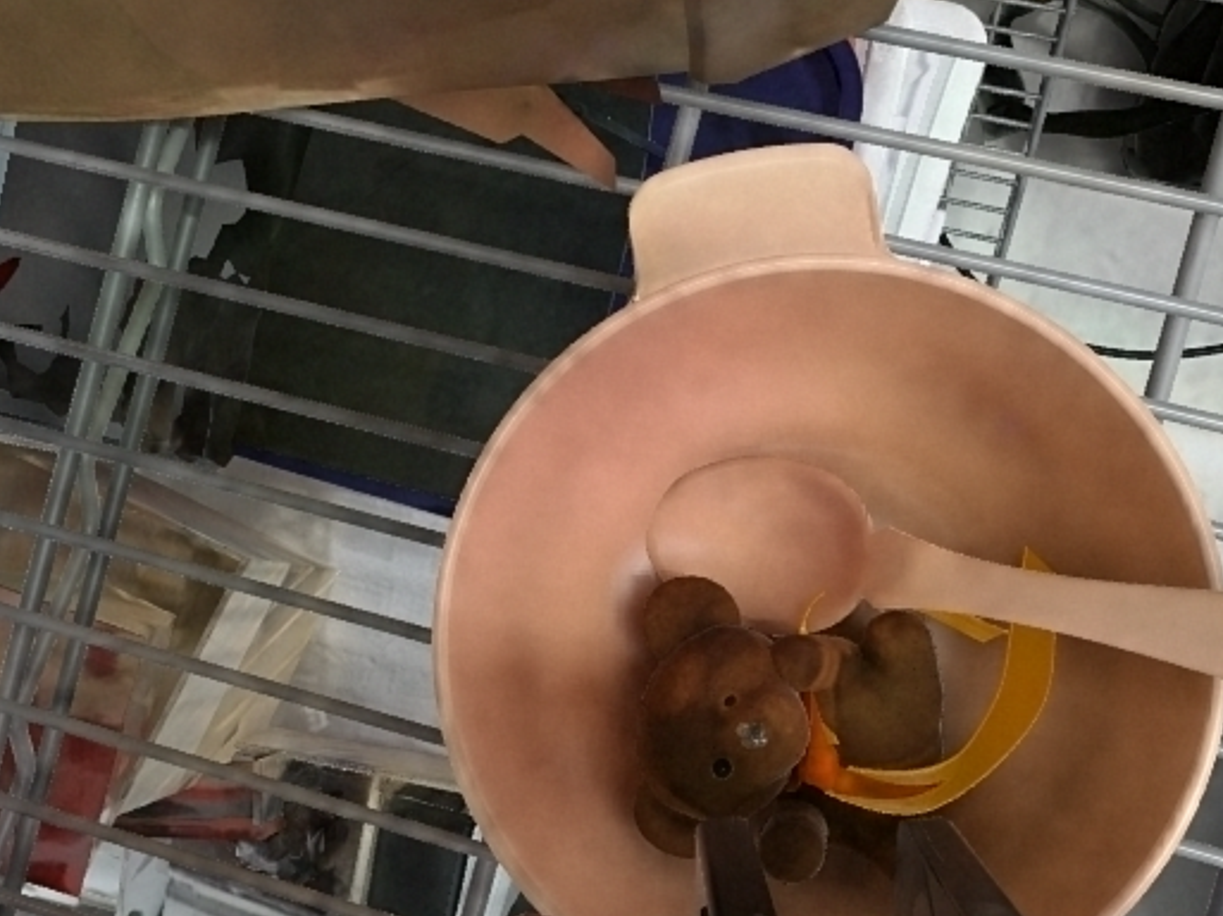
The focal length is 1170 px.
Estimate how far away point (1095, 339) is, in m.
0.925
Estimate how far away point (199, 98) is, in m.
0.244
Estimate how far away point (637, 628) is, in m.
0.232
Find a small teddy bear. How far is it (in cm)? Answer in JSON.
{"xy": [725, 719], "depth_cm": 19.9}
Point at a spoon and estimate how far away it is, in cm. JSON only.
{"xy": [797, 514], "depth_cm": 22.2}
